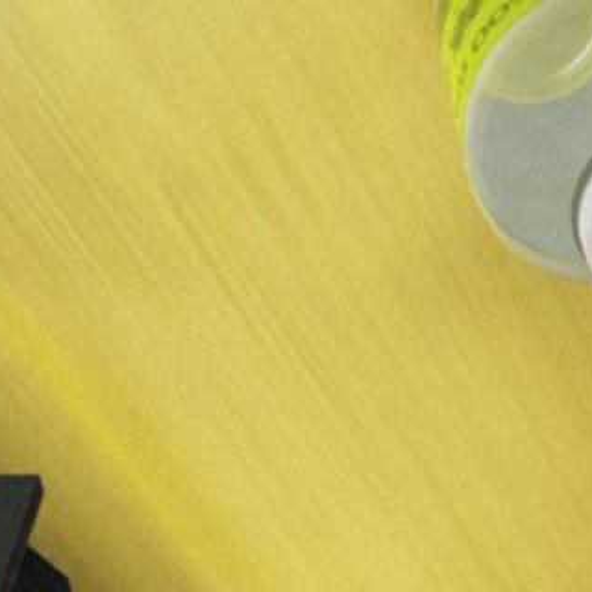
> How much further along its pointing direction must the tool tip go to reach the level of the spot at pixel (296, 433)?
214 millimetres
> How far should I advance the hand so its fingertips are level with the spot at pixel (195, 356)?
221 millimetres
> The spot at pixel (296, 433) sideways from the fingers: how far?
left 30 millimetres
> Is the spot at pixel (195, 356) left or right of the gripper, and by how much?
left 70 millimetres
